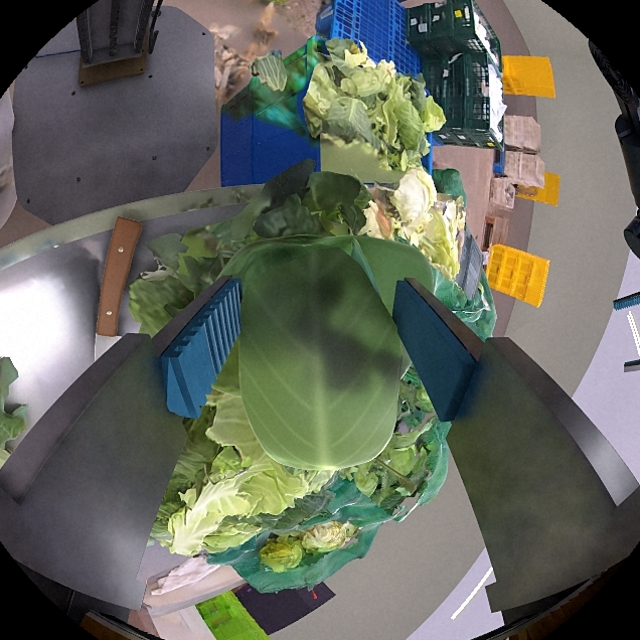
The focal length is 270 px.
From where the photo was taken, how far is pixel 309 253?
3.10 inches

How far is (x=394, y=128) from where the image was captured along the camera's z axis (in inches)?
21.43

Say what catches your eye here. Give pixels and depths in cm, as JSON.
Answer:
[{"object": "knife", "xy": [111, 297], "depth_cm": 18.2}, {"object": "cabbage leaf", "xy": [337, 326], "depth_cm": 8.2}]

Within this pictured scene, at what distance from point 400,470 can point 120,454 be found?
0.700 metres

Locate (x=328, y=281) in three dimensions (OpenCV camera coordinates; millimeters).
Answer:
(3, -12, 79)

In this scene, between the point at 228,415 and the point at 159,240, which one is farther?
the point at 228,415

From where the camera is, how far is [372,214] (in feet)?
1.029

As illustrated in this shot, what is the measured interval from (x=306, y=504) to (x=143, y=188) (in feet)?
2.341

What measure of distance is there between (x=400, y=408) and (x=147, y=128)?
2.654 feet

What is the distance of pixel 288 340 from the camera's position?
0.273 ft

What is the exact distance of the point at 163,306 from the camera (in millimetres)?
200

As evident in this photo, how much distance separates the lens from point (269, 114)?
0.586 meters

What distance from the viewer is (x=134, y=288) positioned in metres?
0.187

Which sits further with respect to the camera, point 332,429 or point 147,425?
point 332,429

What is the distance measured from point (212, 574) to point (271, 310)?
2.885 ft

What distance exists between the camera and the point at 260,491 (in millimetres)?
265

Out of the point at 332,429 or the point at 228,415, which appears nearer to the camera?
the point at 332,429

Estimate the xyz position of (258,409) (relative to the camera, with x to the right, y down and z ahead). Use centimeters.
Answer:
(-2.3, 3.3, 9.5)
